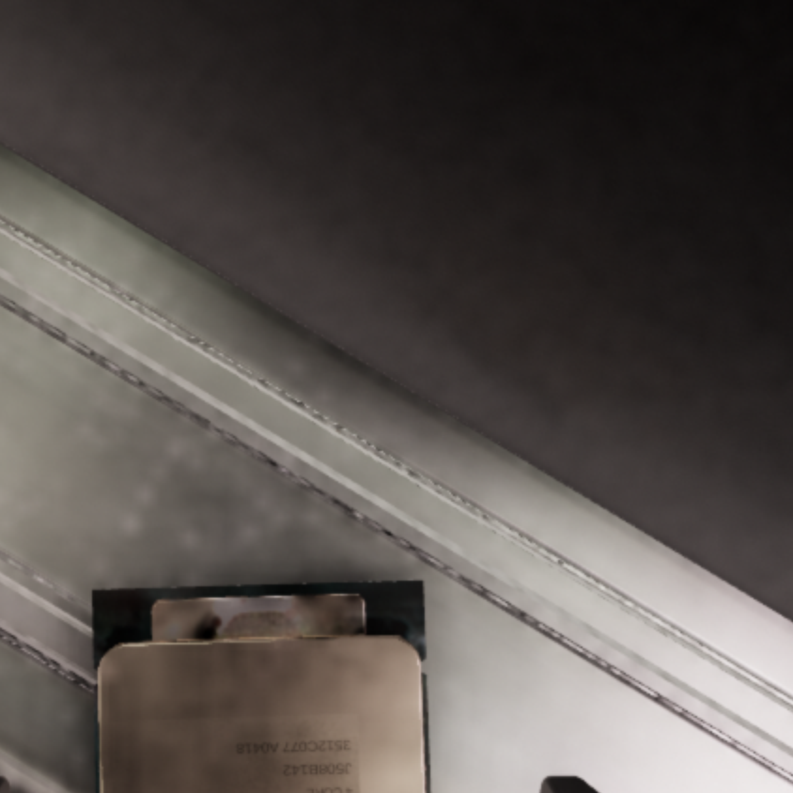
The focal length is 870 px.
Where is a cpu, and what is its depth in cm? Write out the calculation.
Position in the image: (245, 754)
Opposite edges: (96, 788), (430, 776)
Apparent size = sqrt((430 - 96)^2 + (788 - 776)^2) = 334 px
Actual size ≈ 4.3 cm
Depth = focal length * actual size / apparent size = 870 * 4.3 / 334 = 11.2 cm
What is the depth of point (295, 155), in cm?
7.3
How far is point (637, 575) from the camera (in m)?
0.121
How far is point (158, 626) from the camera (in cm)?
11.6
